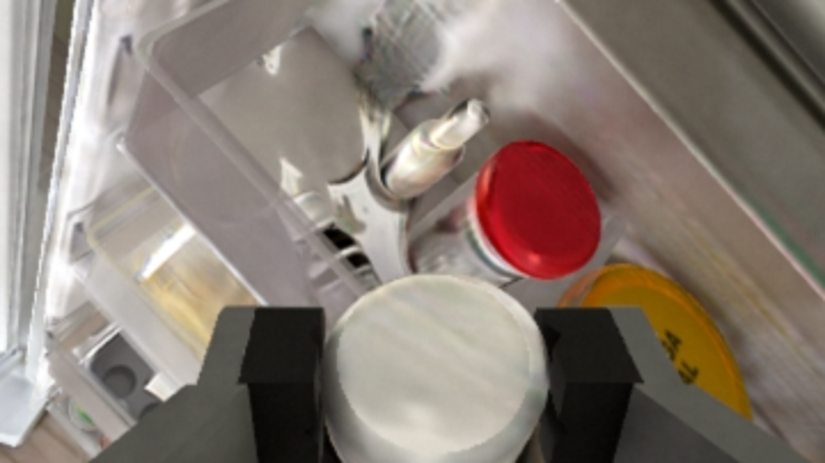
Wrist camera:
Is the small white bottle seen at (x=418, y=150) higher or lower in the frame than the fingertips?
higher
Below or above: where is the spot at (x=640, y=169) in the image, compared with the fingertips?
above
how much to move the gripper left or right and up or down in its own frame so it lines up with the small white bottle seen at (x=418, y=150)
right 9 mm, down 51 mm
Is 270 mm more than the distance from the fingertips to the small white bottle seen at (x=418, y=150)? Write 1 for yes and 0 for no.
1
